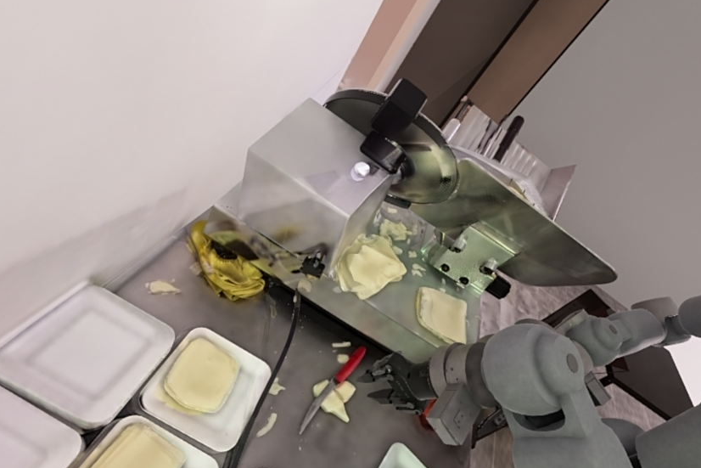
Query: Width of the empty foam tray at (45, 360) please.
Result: 149mm.
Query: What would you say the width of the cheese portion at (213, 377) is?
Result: 93mm.
